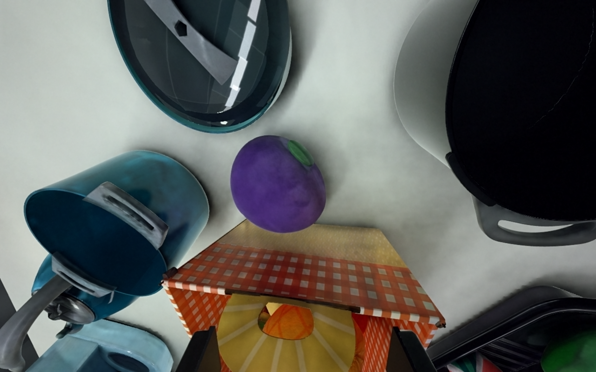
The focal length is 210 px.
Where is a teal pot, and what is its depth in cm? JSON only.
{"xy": [97, 216], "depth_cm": 21.3}
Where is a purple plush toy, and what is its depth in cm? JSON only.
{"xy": [287, 182], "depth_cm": 13.7}
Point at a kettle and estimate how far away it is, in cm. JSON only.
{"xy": [70, 303], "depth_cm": 23.6}
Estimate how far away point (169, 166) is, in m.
0.192
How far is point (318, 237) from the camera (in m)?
0.196
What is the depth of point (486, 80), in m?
0.134
